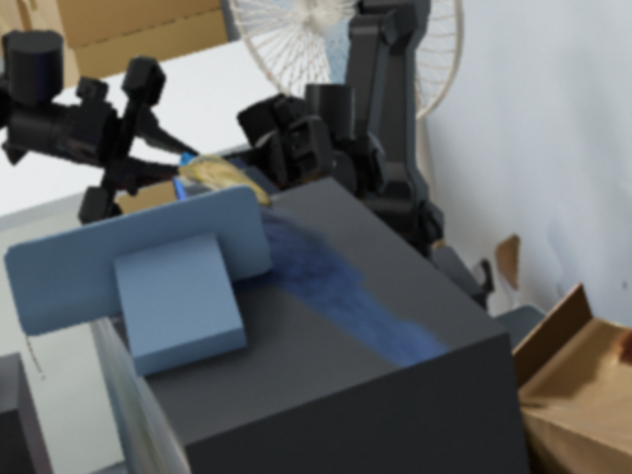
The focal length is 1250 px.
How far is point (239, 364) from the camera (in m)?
0.823
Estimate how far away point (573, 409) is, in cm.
107.7
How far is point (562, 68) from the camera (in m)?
1.779
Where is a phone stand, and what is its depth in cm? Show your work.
Position in the image: (178, 286)
Opposite edges: (125, 318), (230, 289)
Span in pixels = √((230 − 125)² + (318 − 289)²) = 109 px
Real span ≈ 7.6 cm
Distance from the camera = focal length × real span / span in pixels = 1250 × 7.6 / 109 = 87.2 cm
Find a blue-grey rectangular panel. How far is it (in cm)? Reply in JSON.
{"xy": [58, 301], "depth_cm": 91.1}
